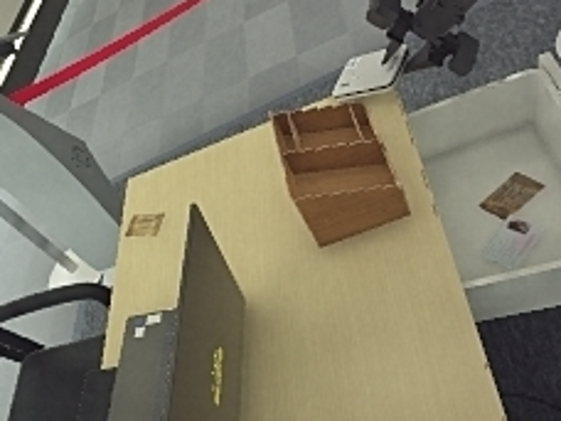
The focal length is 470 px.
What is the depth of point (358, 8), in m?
2.162
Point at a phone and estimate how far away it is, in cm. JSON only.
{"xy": [97, 417], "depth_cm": 75.4}
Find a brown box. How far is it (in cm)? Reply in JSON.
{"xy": [321, 151], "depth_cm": 68.8}
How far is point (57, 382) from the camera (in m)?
1.191
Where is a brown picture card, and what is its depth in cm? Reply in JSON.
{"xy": [513, 193], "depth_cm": 76.4}
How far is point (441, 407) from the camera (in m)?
0.541
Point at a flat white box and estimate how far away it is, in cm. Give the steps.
Position in the image: (358, 75)
Edges: (337, 82), (405, 65)
Size in the image = sqrt((405 - 337)^2 + (82 - 65)^2) = 70 px
Physical size ≈ 12.2 cm
Depth = focal length * physical size / size in the image = 470 * 12.2 / 70 = 81.9 cm
